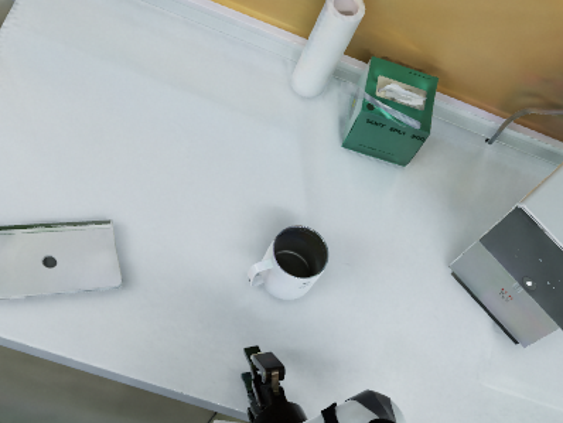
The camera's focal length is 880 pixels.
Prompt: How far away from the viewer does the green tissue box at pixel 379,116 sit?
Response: Roughly 4.5 ft.

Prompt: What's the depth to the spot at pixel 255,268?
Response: Roughly 4.1 ft.

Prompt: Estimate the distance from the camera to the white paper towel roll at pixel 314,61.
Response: Roughly 4.6 ft.

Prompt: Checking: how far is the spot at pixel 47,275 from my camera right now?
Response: Roughly 4.0 ft.

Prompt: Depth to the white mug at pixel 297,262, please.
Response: Roughly 4.4 ft.

